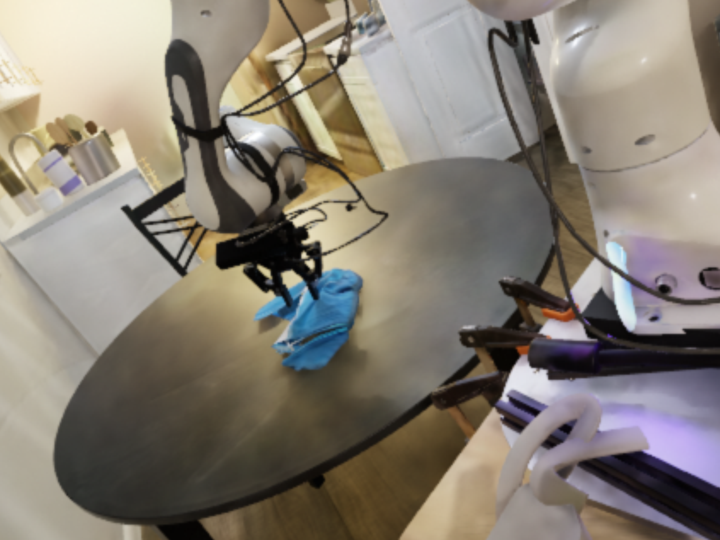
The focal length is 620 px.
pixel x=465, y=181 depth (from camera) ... 1.363 m
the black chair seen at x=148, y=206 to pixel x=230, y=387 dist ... 1.317 m
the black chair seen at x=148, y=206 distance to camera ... 2.211 m
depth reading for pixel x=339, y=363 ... 0.975 m
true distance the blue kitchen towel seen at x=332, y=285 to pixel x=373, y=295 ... 0.076 m
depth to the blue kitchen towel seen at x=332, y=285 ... 1.125 m
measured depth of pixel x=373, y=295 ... 1.112 m
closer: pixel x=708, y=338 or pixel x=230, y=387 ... Pixel x=708, y=338
